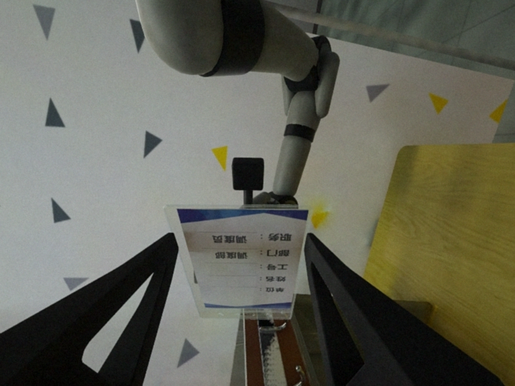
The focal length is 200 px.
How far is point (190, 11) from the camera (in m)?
0.164
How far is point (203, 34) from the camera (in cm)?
17.6
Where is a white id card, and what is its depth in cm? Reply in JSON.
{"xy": [216, 256], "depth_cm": 12.0}
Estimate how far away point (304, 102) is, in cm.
38.9
